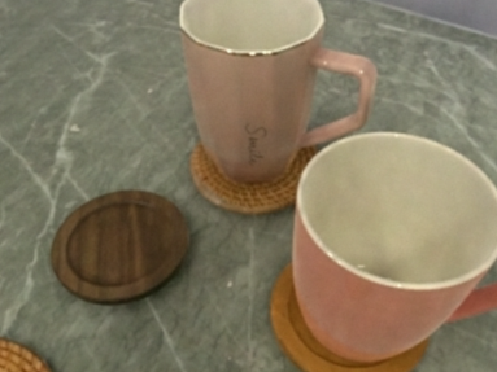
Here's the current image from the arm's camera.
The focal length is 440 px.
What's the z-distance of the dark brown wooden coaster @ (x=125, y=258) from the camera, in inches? 11.3
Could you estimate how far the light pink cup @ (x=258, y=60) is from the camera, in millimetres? 230
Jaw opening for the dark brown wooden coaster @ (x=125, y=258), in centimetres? 8.9
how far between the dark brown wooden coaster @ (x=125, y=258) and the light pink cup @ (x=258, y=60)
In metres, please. 0.149
